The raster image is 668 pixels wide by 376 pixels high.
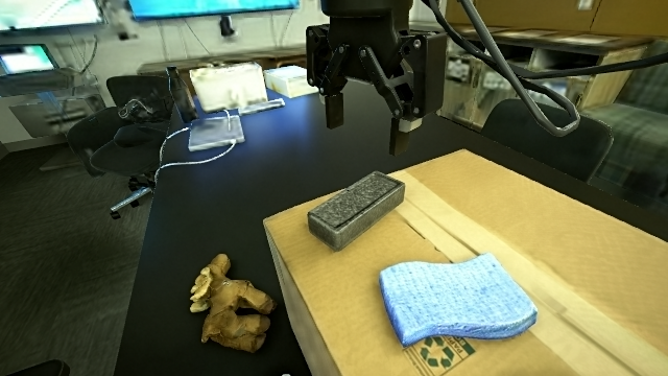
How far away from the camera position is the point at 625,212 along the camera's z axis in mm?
730

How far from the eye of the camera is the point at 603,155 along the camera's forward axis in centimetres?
92.8

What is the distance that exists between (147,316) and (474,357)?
587 millimetres

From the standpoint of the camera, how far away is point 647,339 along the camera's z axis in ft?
0.707

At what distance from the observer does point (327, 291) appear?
10.64 inches

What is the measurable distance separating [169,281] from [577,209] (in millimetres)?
730

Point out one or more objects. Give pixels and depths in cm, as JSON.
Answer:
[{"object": "dark bottle", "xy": [186, 115], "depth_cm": 141.3}, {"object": "brown moose plushie", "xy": [231, 324], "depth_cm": 48.6}, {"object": "blue sponge", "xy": [480, 284], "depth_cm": 24.6}, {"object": "dark grey duster", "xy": [352, 202], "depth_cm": 33.6}, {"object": "flat silver box", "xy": [204, 131], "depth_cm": 128.1}, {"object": "white crate", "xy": [236, 80], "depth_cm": 152.1}]

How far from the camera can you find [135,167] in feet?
5.638

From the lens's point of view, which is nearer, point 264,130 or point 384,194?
point 384,194

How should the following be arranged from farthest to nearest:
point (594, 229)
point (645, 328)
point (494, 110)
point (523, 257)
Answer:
point (494, 110) > point (594, 229) > point (523, 257) > point (645, 328)

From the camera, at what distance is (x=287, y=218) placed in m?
0.361

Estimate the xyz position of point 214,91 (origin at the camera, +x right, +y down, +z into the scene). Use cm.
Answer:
(-63.2, -51.1, 150.0)

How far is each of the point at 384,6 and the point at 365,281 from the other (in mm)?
234

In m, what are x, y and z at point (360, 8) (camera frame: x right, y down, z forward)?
(0.019, -0.130, 0.205)

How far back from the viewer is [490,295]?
0.237 meters

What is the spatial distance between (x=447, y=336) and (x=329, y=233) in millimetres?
141

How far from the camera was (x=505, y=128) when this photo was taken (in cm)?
126.5

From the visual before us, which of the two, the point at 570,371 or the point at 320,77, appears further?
the point at 320,77
